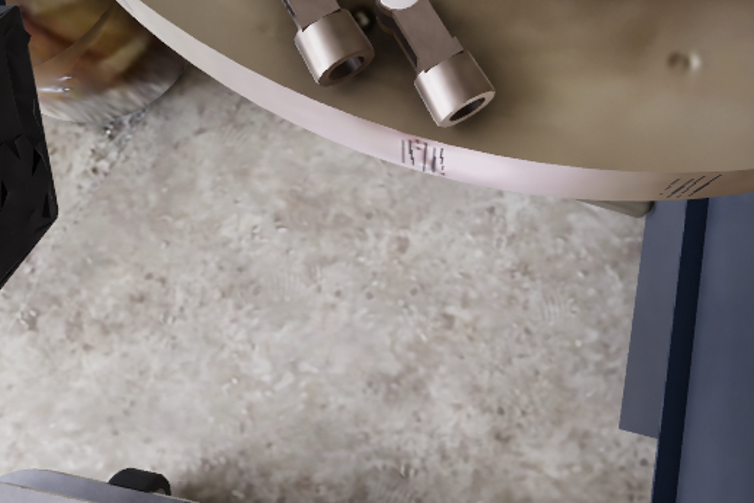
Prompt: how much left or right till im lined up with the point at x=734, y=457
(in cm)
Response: 15.7 to the right

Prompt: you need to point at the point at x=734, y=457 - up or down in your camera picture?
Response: down

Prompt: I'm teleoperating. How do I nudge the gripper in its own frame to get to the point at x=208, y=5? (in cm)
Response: 4.9 to the left; 1.2 down; 9.5 forward

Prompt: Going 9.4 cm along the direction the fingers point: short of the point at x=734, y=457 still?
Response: yes

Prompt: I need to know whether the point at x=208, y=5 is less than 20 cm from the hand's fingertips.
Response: yes

